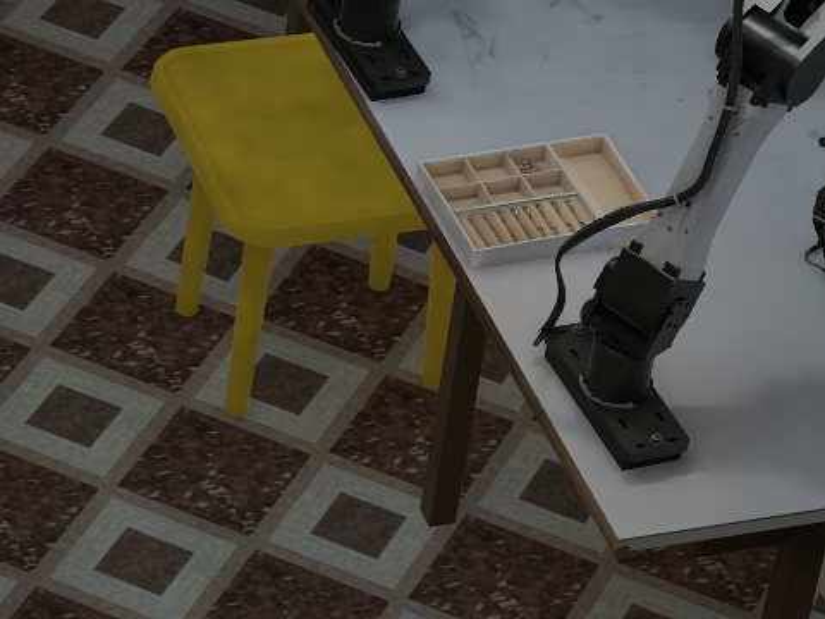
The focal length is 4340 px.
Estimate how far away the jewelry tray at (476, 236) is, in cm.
472.5
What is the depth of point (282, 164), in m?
5.174
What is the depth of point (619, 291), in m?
4.177
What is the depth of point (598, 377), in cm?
421.1
